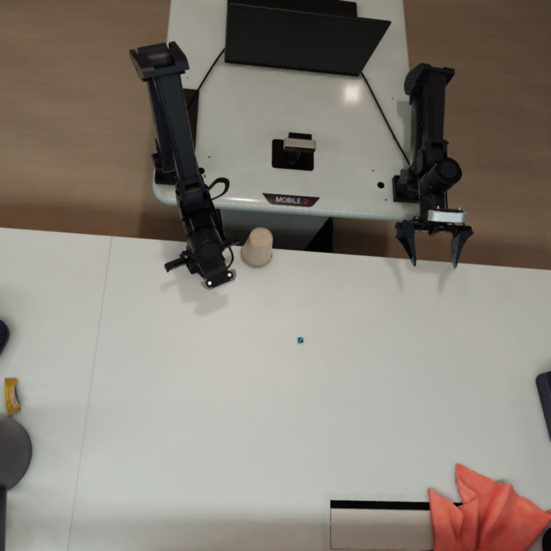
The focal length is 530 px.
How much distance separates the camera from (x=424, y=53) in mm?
2564

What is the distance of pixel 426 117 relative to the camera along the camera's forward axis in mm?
1269

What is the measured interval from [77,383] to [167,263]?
31.6 cm

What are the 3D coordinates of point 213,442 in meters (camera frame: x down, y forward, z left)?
(0.352, 1.123, 0.130)

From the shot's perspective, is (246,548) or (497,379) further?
(497,379)

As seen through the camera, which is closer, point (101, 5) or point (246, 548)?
point (246, 548)

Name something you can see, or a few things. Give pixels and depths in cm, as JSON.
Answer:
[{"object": "orange cloth", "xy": [494, 512], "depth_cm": 112.7}, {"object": "snack bar", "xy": [10, 398], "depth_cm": 108.1}]

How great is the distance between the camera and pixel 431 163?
3.980ft

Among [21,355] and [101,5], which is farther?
[101,5]

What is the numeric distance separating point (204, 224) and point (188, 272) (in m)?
0.245

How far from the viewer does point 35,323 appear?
1154 mm

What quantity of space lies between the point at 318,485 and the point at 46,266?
0.768 metres

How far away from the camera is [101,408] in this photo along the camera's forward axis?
111.5cm

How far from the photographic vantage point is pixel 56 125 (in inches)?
84.83

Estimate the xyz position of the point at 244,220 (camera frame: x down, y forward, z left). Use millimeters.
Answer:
(-177, 1707, 101)

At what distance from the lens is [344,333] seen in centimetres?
124.5

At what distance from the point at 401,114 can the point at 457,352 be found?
0.672 meters

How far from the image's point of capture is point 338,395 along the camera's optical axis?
47.01 inches
